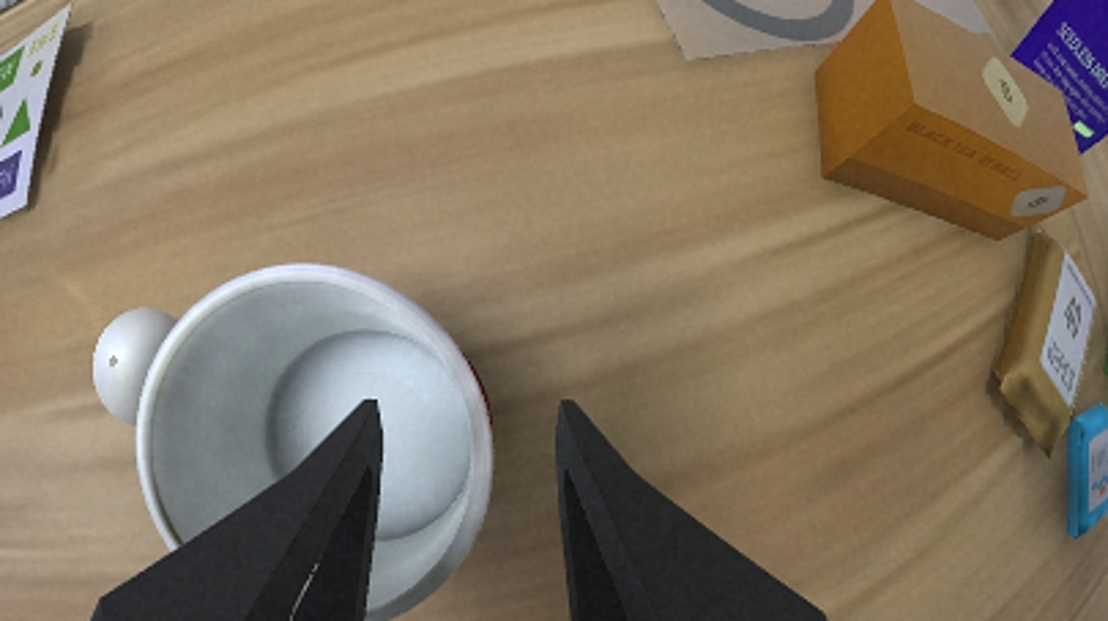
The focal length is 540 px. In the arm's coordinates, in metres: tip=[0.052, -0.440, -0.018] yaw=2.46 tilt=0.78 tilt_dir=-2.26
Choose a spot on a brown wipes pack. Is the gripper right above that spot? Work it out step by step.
Brown wipes pack: at (1049, 337)
Where the gripper would land: (472, 415)
Gap right in the picture ≈ 0.321 m
Gap up in the picture ≈ 0.007 m
Picture right, in the arm's axes = (cos(yaw), sin(yaw)) = (cos(2.46), sin(2.46)) = (-0.777, 0.630)
Picture up, in the arm's axes = (-sin(yaw), cos(yaw)) = (-0.630, -0.777)
Move = gap right * picture right + gap up * picture up = 0.321 * (-0.777, 0.630) + 0.007 * (-0.630, -0.777) = (-0.254, 0.197) m
New position = tip + move = (0.052, -0.440) + (-0.254, 0.197) = (-0.202, -0.243) m
Length of the move = sqrt((-0.254)^2 + 0.197^2) = 0.321 m
Lined up (within 0.02 m)? 0.321 >= 0.02, so no
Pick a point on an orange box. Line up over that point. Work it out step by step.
Orange box: at (961, 94)
Where the gripper would land: (472, 415)
Gap right in the picture ≈ 0.215 m
Gap up in the picture ≈ 0.116 m
Picture right, in the arm's axes = (cos(yaw), sin(yaw)) = (cos(2.46), sin(2.46)) = (-0.777, 0.630)
Picture up, in the arm's axes = (-sin(yaw), cos(yaw)) = (-0.630, -0.777)
Move = gap right * picture right + gap up * picture up = 0.215 * (-0.777, 0.630) + 0.116 * (-0.630, -0.777) = (-0.240, 0.045) m
New position = tip + move = (0.052, -0.440) + (-0.240, 0.045) = (-0.188, -0.395) m
Length of the move = sqrt((-0.240)^2 + 0.045^2) = 0.244 m
Lined up already (within 0.02 m)? 0.244 >= 0.02, so no
